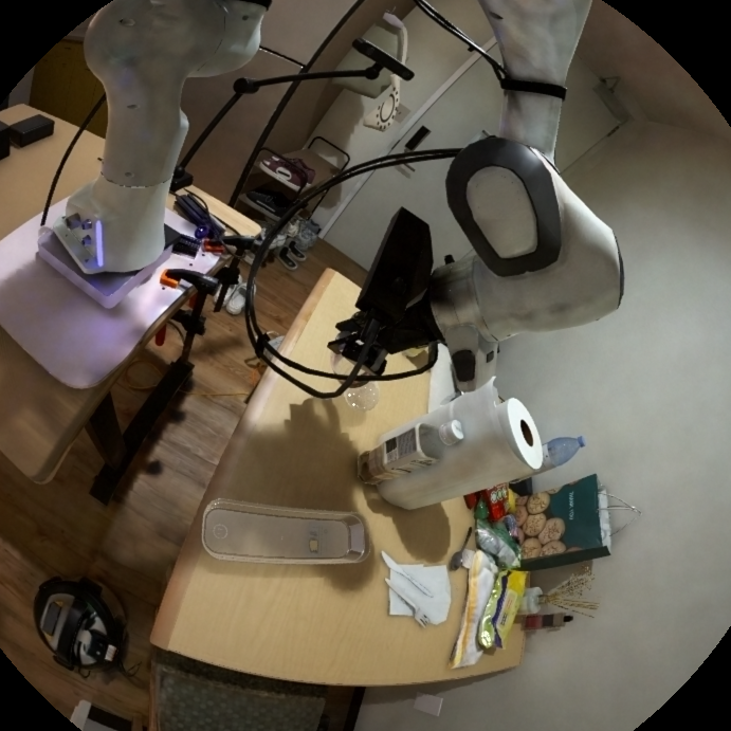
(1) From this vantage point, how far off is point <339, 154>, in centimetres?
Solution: 181.3
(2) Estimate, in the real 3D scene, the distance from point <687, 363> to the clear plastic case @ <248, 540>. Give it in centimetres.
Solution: 120.8
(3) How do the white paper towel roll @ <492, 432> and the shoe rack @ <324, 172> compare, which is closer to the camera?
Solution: white paper towel roll
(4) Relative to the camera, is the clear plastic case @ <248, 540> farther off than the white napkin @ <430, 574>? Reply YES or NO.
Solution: NO.
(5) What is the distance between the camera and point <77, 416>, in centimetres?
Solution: 26.8
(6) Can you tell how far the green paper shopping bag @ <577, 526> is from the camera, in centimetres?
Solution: 57.2
